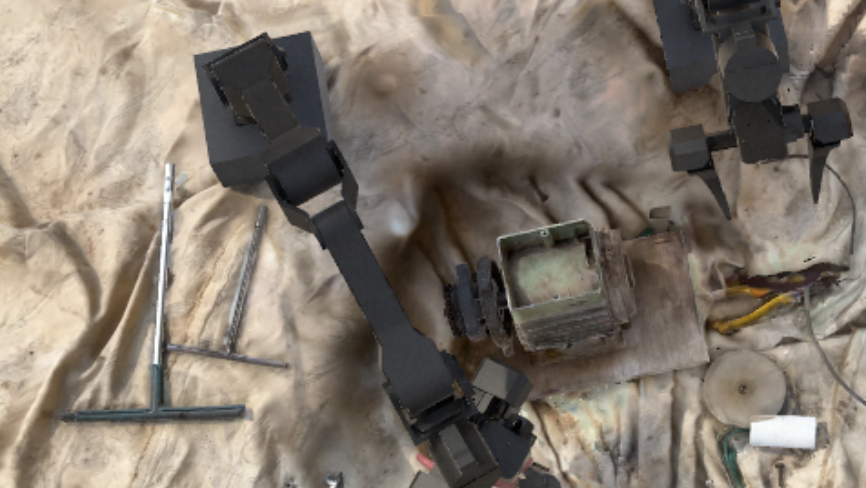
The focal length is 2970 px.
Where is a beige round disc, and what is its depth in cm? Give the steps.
Position in the image: (732, 372)
Opposite edges: (704, 388), (785, 388)
Span in pixels = 785 - 704 = 81 px
Physical span ~ 9.3 cm
Depth = focal length * physical span / span in pixels = 2970 * 9.3 / 81 = 341.0 cm
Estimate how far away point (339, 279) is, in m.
3.449
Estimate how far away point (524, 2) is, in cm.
354.7
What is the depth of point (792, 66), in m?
3.492
